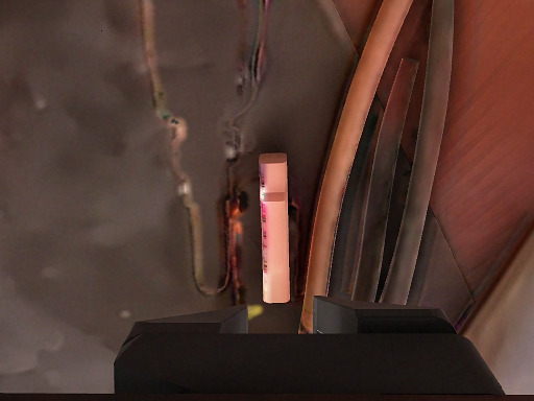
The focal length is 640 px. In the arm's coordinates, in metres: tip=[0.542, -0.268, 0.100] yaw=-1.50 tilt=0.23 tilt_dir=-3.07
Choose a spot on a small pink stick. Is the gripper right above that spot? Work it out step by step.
Small pink stick: at (277, 255)
Spot straight below the gripper: (278, 248)
Error right in the picture ~ 0.000 m
Error up in the picture ~ -0.003 m
Picture right, in the arm's axes = (cos(yaw), sin(yaw)) = (cos(-1.50), sin(-1.50)) = (0.071, -0.997)
Picture up, in the arm's axes = (-sin(yaw), cos(yaw)) = (0.997, 0.071)
Move = error right * picture right + error up * picture up = 0.000 * (0.071, -0.997) + (-0.003) * (0.997, 0.071) = (-0.003, 0.000) m
Target = tip + move = (0.542, -0.268) + (-0.003, 0.000) = (0.539, -0.268) m
Length of the move = sqrt((-0.003)**2 + 0.000**2) = 0.003 m
Lined up (within 0.02 m)? 0.003 < 0.02, so yes
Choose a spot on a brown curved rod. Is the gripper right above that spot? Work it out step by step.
Brown curved rod: at (319, 264)
Spot straight below the gripper: (278, 248)
Error right in the picture ~ 0.017 m
Error up in the picture ~ -0.012 m
Picture right, in the arm's axes = (cos(yaw), sin(yaw)) = (cos(-1.50), sin(-1.50)) = (0.071, -0.997)
Picture up, in the arm's axes = (-sin(yaw), cos(yaw)) = (0.997, 0.071)
Move = error right * picture right + error up * picture up = 0.017 * (0.071, -0.997) + (-0.012) * (0.997, 0.071) = (-0.011, -0.018) m
Target = tip + move = (0.542, -0.268) + (-0.011, -0.018) = (0.531, -0.286) m
Length of the move = sqrt((-0.011)**2 + (-0.018)**2) = 0.021 m
Lined up (within 0.02 m)? 0.021 >= 0.02, so no
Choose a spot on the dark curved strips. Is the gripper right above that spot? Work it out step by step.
Dark curved strips: at (441, 9)
Spot straight below the gripper: (278, 248)
Error right in the picture ~ 0.054 m
Error up in the picture ~ 0.086 m
Picture right, in the arm's axes = (cos(yaw), sin(yaw)) = (cos(-1.50), sin(-1.50)) = (0.071, -0.997)
Picture up, in the arm's axes = (-sin(yaw), cos(yaw)) = (0.997, 0.071)
Move = error right * picture right + error up * picture up = 0.054 * (0.071, -0.997) + 0.086 * (0.997, 0.071) = (0.090, -0.048) m
Target = tip + move = (0.542, -0.268) + (0.090, -0.048) = (0.632, -0.316) m
Length of the move = sqrt(0.090**2 + (-0.048)**2) = 0.102 m
Lined up (within 0.02 m)? 0.102 >= 0.02, so no
